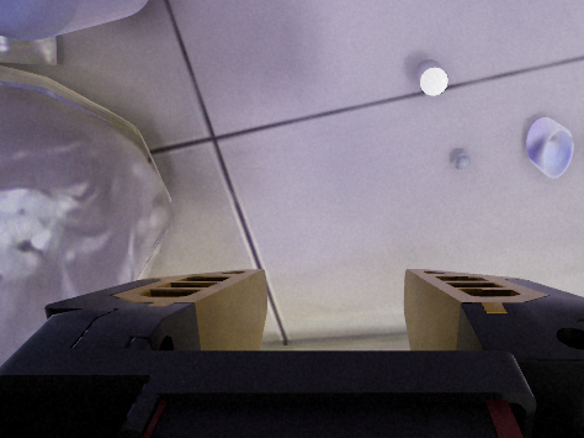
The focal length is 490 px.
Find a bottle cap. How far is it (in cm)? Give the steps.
Position in the image: (552, 143)
Opposite edges: (529, 129), (569, 163)
Size in pixels = sqrt((569 - 529)^2 + (163 - 129)^2) = 52 px
Physical size: about 3.1 cm
Distance = focal length * physical size / size in pixels = 490 * 3.1 / 52 = 29.2 cm
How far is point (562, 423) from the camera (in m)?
0.077
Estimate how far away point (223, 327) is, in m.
0.106
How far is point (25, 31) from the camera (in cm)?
18.2
